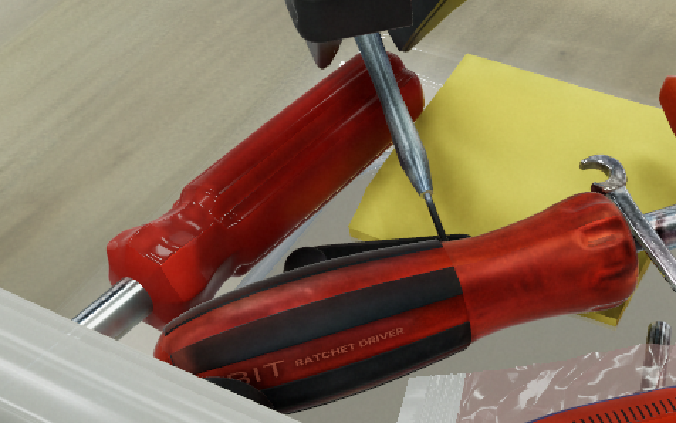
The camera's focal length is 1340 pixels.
In the actual world, the spot at pixel <672, 215> is how far from the spot at pixel <475, 139>? Use a full sentence. Answer: The spot at pixel <672, 215> and the spot at pixel <475, 139> sit about 2.7 in from each other.
Please report the distance between the lens and the spot at pixel <580, 188>. Use a full sentence. Answer: In this image, the depth of the spot at pixel <580, 188> is roughly 13.8 in.
Work out how far the spot at pixel <385, 354> is from the camera's viewpoint. Use a full sentence. Answer: The spot at pixel <385, 354> has a depth from the camera of 11.6 in.
